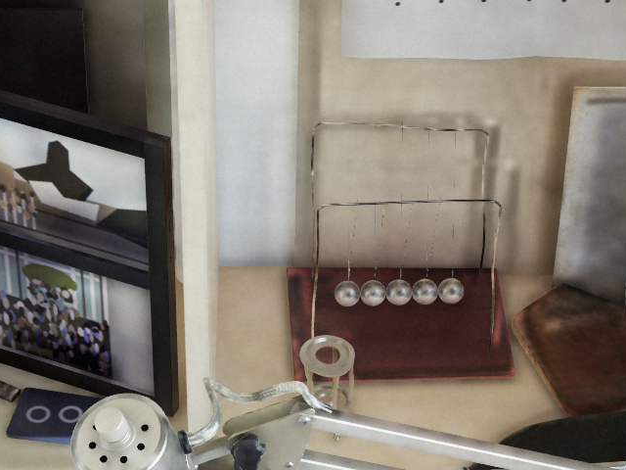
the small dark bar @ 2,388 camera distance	1.8 meters
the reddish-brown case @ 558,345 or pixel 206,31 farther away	the reddish-brown case @ 558,345
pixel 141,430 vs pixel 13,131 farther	pixel 13,131
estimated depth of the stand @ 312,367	1.7 meters
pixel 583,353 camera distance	1.9 meters
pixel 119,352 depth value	1.8 meters
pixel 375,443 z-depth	1.8 meters
